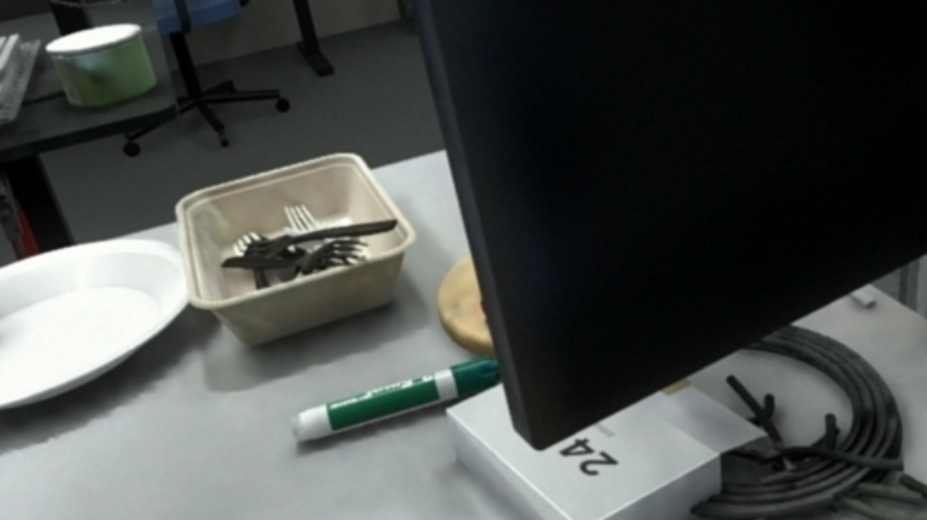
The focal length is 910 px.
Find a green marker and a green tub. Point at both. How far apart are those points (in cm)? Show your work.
Green marker: at (410, 396), depth ≈ 52.0 cm
Green tub: at (133, 73), depth ≈ 103.5 cm
Difference in the image plane ≈ 47.6 cm
Depth difference = 103.5 - 52.0 = 51.5 cm
Straight-line distance = √(difference in the image plane² + depth difference²) = √(47.6² + 51.5²) = 70.1 cm
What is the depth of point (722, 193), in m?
0.245
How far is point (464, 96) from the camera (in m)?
0.198
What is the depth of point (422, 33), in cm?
19.7
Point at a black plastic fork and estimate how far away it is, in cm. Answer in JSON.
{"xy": [373, 228], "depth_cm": 62.3}
